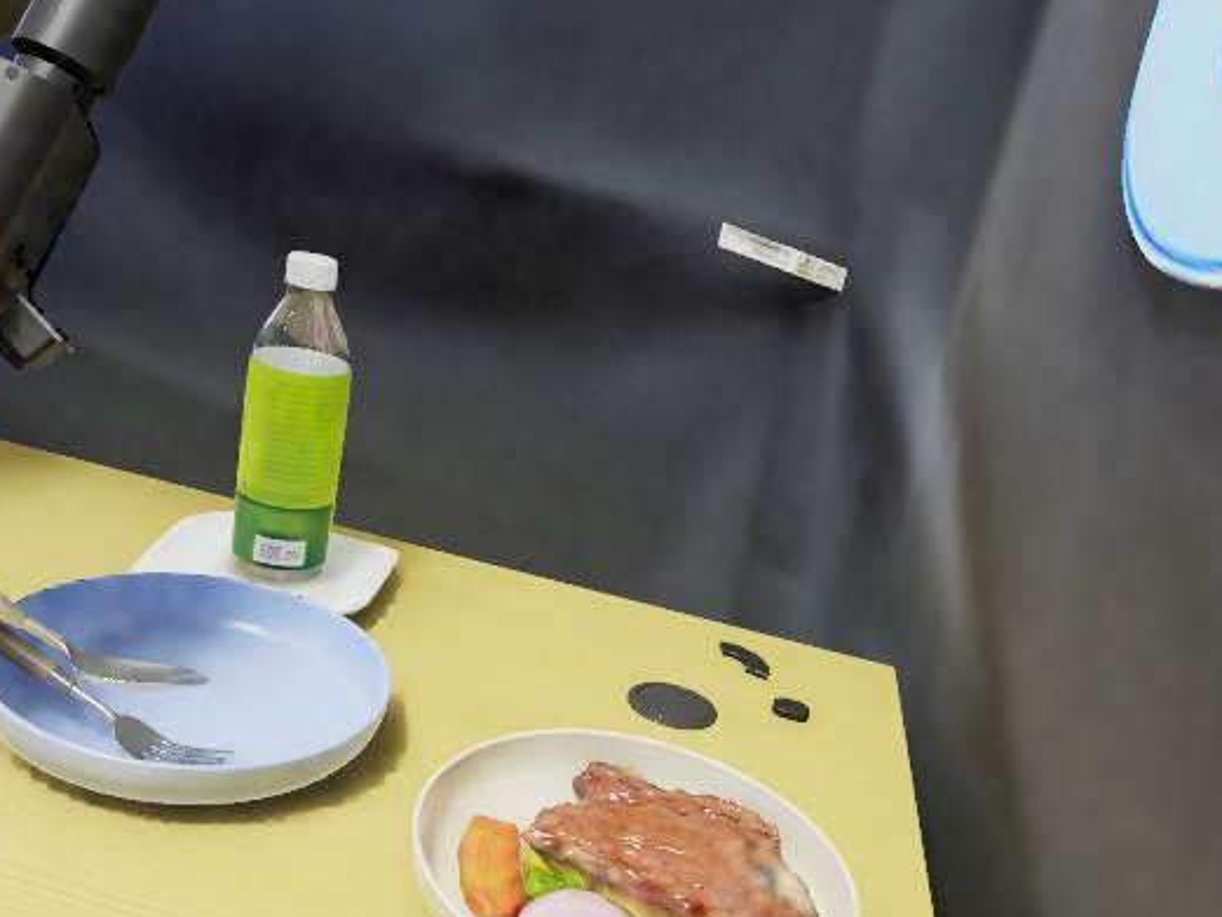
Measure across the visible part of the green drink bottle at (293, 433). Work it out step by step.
Real span ≈ 6.2 cm
Edges: (241, 428), (341, 439)
Span in pixels = √((341 - 241)² + (439 - 428)²) = 101 px
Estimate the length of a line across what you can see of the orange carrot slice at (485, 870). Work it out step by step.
Real span ≈ 2.9 cm
Edges: (459, 873), (520, 868)
Span in pixels = √((520 - 459)² + (873 - 868)²) = 61 px
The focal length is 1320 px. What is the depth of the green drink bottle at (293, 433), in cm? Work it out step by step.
Distance = focal length × real span / span in pixels = 1320 × 6.2 / 101 = 81.0 cm
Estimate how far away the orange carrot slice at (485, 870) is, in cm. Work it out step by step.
Distance = focal length × real span / span in pixels = 1320 × 2.9 / 61 = 62.8 cm
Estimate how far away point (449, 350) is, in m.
1.371
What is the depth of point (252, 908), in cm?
56.3
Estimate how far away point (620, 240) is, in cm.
126.8
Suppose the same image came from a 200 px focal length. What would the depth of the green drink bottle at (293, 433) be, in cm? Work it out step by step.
Distance = focal length × real span / span in pixels = 200 × 6.2 / 101 = 12.3 cm
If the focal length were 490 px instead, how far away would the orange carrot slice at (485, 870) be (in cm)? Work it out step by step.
Distance = focal length × real span / span in pixels = 490 × 2.9 / 61 = 23.3 cm
